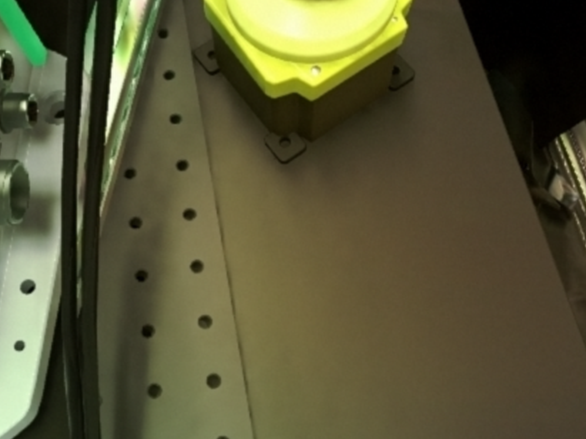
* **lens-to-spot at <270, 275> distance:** 13.5 in
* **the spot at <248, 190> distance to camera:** 14.1 in
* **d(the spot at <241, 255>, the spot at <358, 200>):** 2.5 in
